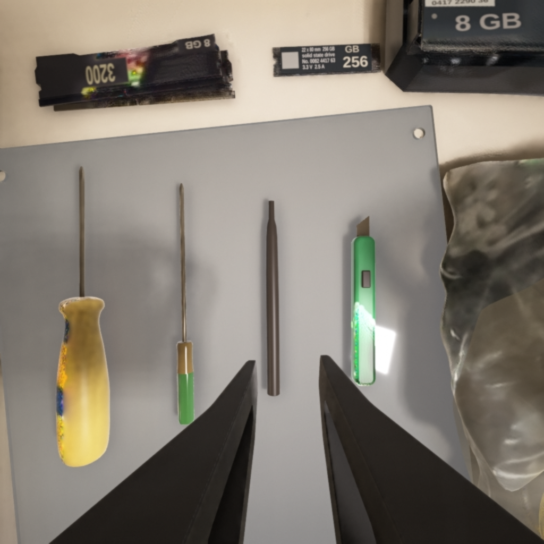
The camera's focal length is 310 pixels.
**How far into the scene is the green handled screwdriver located at <185, 364>, counting from the camera? Round it.**
Close to 8 inches.

**Please tell me the depth of the green cutter located at <365, 377> as seen from the camera. Round it.**
Roughly 8 inches from the viewpoint.

**Would you say the black ram stick located at <65, 85> or pixel <342, 535> is farther from the camera?**
The black ram stick located at <65, 85>, by depth.

**Pixel <459, 61> further away than the small black ssd stick located at <328, 65>? Reply YES or NO.**
NO.

**6 inches: is pixel <531, 62> farther than that from the camera? Reply YES or NO.**
YES.

**Depth reading at pixel <65, 343>? Round it.**
It's about 8 inches away.

**Camera distance of pixel <532, 36>? Round it.**
Depth: 7 inches.

